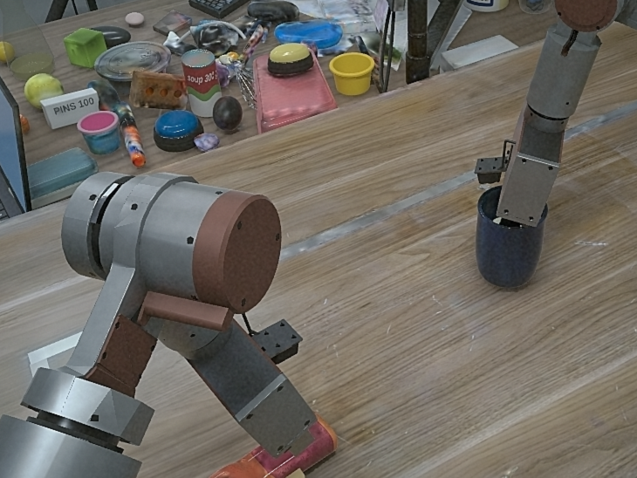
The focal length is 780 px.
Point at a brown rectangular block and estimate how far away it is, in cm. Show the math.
Pixel: (149, 97)
Opposite edges: (157, 108), (161, 73)
Apparent size = sqrt((161 - 157)**2 + (108 - 73)**2) = 35 px
True size ~ 6.4 cm
Depth = focal length * true size / apparent size = 780 * 6.4 / 35 = 142.6 cm
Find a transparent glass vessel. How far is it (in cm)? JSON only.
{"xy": [34, 54], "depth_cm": 150.9}
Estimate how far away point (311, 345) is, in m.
0.89
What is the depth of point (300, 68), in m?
1.41
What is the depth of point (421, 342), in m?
0.89
